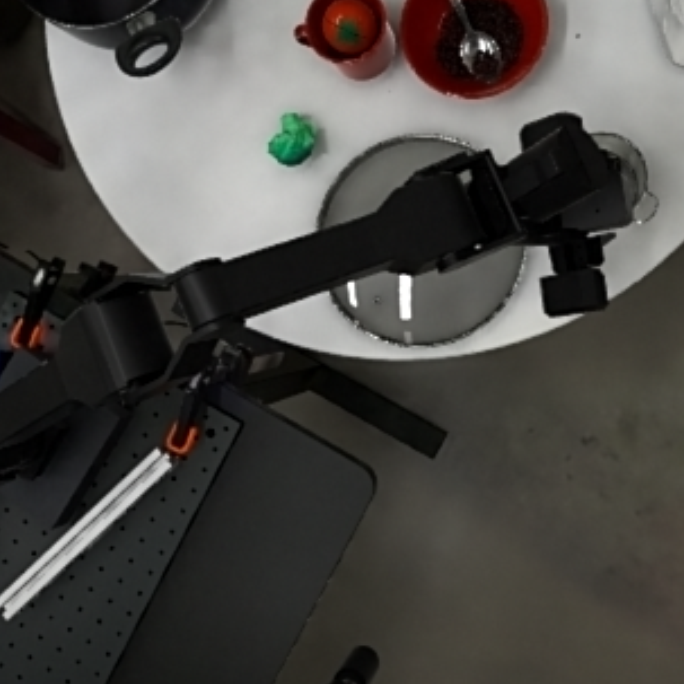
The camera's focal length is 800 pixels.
which nearer the red bowl located at 434,1 or the spot at 44,143:
the red bowl located at 434,1
sensor-to-spot at 217,628 distance:
91.7 cm
camera depth of the spot at 615,5:
85.1 cm
distance the red bowl located at 434,1 to the spot at 615,5:
20.5 cm
the spot at 197,138 camera range:
98.7 cm
